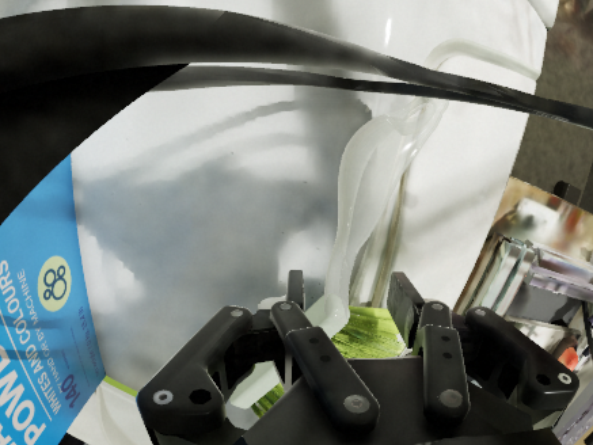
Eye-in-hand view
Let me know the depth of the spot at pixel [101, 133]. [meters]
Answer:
0.180 m
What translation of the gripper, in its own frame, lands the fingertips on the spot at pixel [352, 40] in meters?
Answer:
0.002 m right, then 0.131 m up, then 0.018 m forward
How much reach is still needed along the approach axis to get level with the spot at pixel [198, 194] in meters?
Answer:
0.035 m
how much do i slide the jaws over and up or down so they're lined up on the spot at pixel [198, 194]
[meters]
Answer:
0.086 m left, then 0.043 m up
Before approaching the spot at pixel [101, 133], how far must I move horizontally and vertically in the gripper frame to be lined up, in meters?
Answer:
0.155 m left, then 0.087 m up
